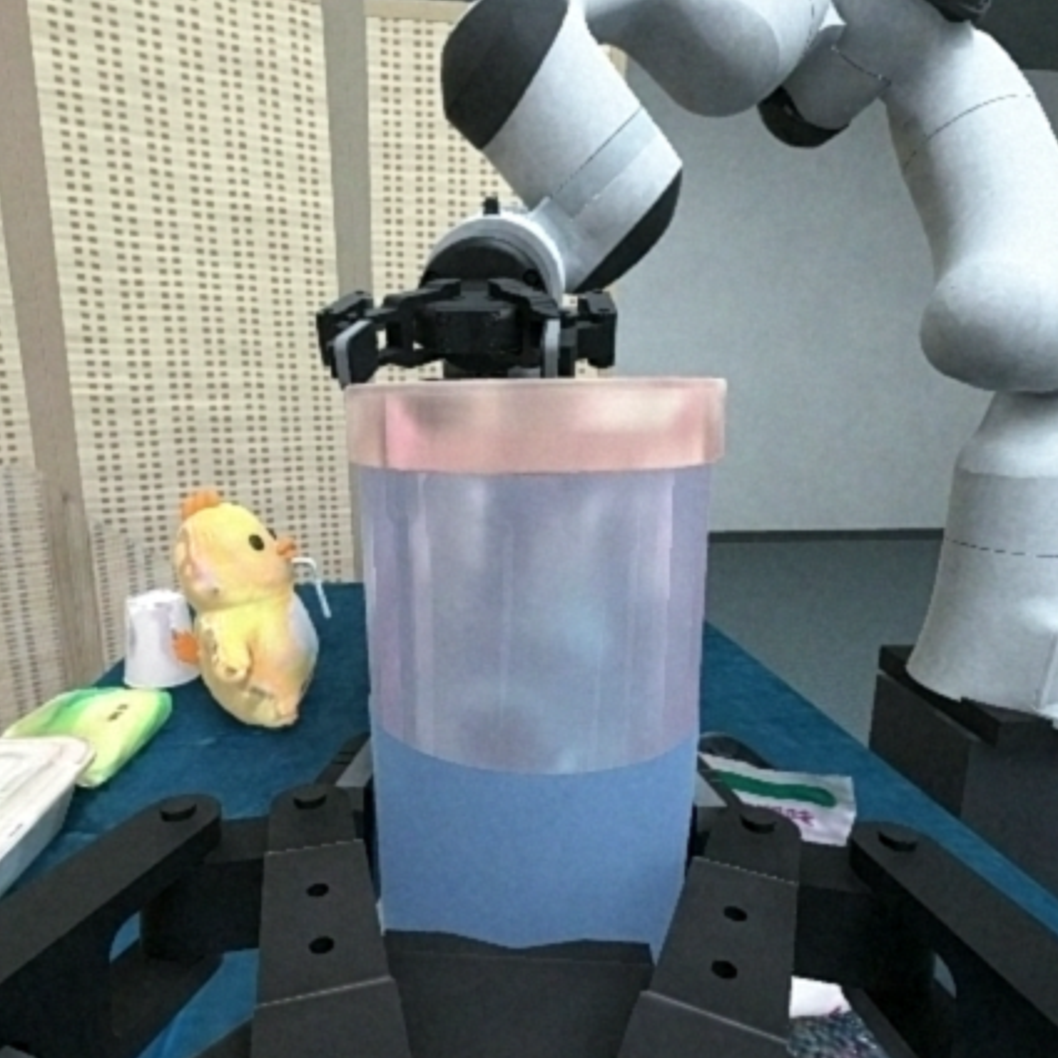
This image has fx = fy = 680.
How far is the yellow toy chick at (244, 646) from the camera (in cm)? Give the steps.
Actual size ≈ 18.2 cm
Edge pixels: (243, 721), (248, 510)
Size in the image = √((248 − 243)² + (721 − 510)²) = 211 px
Distance = focal length × actual size / size in the image = 680 × 18.2 / 211 = 58.7 cm
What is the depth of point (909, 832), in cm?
9.7
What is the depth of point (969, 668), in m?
0.614
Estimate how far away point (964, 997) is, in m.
0.077
